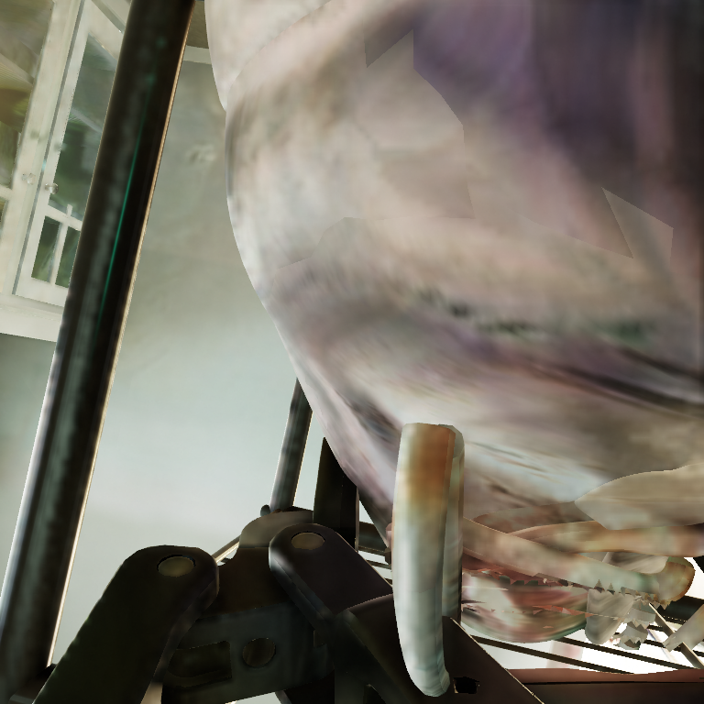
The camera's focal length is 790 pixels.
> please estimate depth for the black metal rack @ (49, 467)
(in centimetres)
17.7
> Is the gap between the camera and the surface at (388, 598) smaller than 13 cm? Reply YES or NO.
YES.
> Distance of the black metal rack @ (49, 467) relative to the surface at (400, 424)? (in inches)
4.5
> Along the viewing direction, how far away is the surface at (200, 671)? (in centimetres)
11.4
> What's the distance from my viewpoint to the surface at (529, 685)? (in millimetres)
94
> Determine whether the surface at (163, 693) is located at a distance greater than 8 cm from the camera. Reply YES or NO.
YES.
